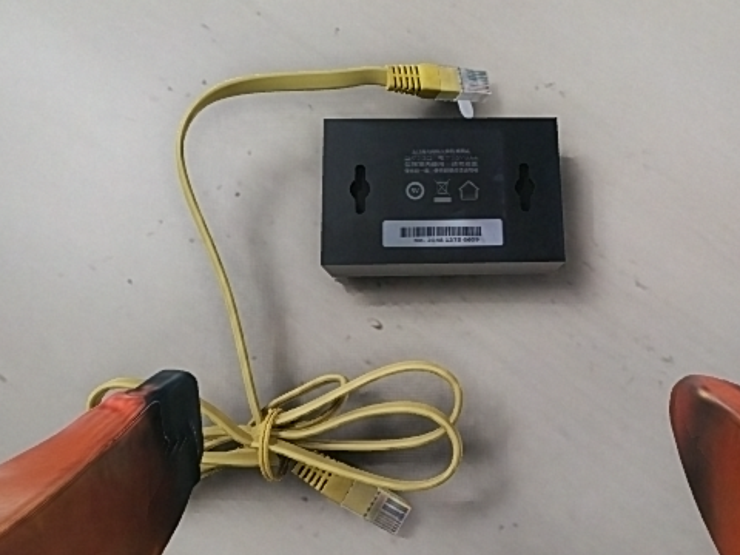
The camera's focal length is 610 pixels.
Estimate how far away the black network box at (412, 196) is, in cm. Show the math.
Real size ≈ 8.2 cm
Edge pixels: (322, 198), (561, 195)
Size in the image = √((561 − 322)² + (198 − 195)²) = 239 px
Depth = focal length × real size ÷ size in the image = 610 × 8.2 ÷ 239 = 20.9 cm
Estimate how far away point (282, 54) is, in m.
0.242
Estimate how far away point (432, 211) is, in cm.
20.8
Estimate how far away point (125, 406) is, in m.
0.100
